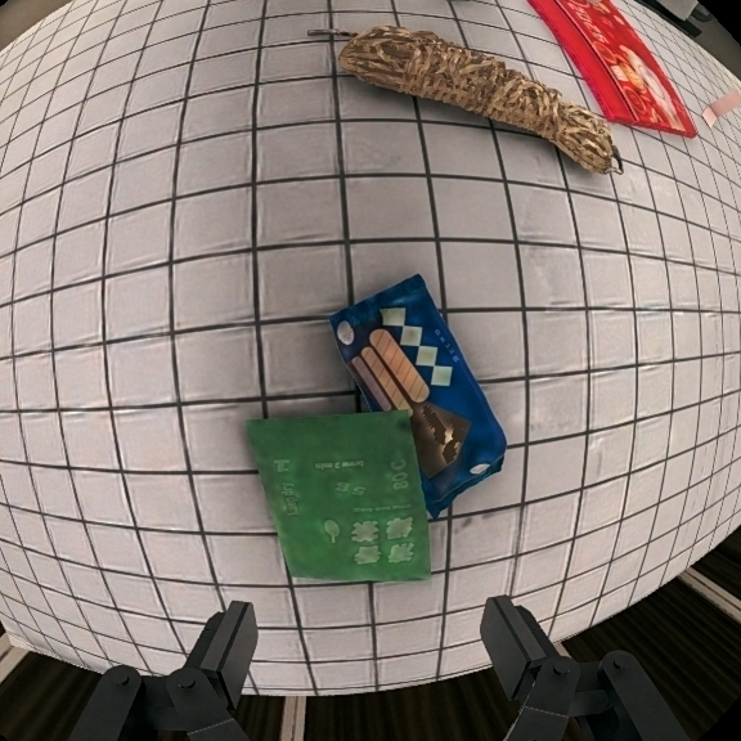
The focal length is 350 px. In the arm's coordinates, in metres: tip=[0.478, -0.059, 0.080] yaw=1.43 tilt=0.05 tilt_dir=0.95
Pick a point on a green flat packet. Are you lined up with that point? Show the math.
Green flat packet: pixel (335, 516)
Where the gripper would land: (361, 545)
Error right in the picture ≈ -0.012 m
Error up in the picture ≈ 0.016 m
Picture right, in the arm's axes = (cos(yaw), sin(yaw)) = (cos(1.43), sin(1.43)) = (0.140, 0.990)
Picture up, in the arm's axes = (-sin(yaw), cos(yaw)) = (-0.990, 0.140)
Move = error right * picture right + error up * picture up = -0.012 * (0.140, 0.990) + 0.016 * (-0.990, 0.140) = (-0.018, -0.010) m
Goal = tip + move = (0.478, -0.059) + (-0.018, -0.010) = (0.460, -0.069) m
Length of the move = sqrt((-0.018)^2 + (-0.010)^2) = 0.021 m
Lined up (within 0.02 m)? 0.021 >= 0.02, so no
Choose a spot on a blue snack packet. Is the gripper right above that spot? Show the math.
Blue snack packet: pixel (413, 344)
Where the gripper would land: (361, 545)
Error right in the picture ≈ 0.021 m
Error up in the picture ≈ 0.100 m
Picture right, in the arm's axes = (cos(yaw), sin(yaw)) = (cos(1.43), sin(1.43)) = (0.140, 0.990)
Picture up, in the arm's axes = (-sin(yaw), cos(yaw)) = (-0.990, 0.140)
Move = error right * picture right + error up * picture up = 0.021 * (0.140, 0.990) + 0.100 * (-0.990, 0.140) = (-0.096, 0.035) m
Goal = tip + move = (0.478, -0.059) + (-0.096, 0.035) = (0.382, -0.024) m
Length of the move = sqrt((-0.096)^2 + 0.035^2) = 0.102 m
Lined up (within 0.02 m)? 0.102 >= 0.02, so no
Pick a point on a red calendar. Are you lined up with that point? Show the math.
Red calendar: pixel (623, 102)
Where the gripper would land: (361, 545)
Error right in the picture ≈ 0.210 m
Error up in the picture ≈ 0.300 m
Picture right, in the arm's axes = (cos(yaw), sin(yaw)) = (cos(1.43), sin(1.43)) = (0.140, 0.990)
Picture up, in the arm's axes = (-sin(yaw), cos(yaw)) = (-0.990, 0.140)
Move = error right * picture right + error up * picture up = 0.210 * (0.140, 0.990) + 0.300 * (-0.990, 0.140) = (-0.268, 0.250) m
Goal = tip + move = (0.478, -0.059) + (-0.268, 0.250) = (0.210, 0.191) m
Length of the move = sqrt((-0.268)^2 + 0.250^2) = 0.367 m
Lined up (within 0.02 m)? 0.367 >= 0.02, so no
